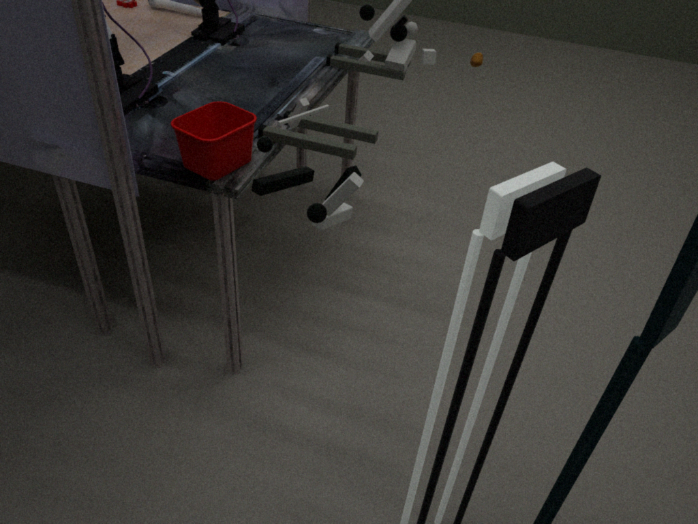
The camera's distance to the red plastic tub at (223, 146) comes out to 1.48 m.
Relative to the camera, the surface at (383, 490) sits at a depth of 1.74 m.
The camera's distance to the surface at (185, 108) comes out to 1.83 m.
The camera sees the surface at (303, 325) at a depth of 2.22 m.
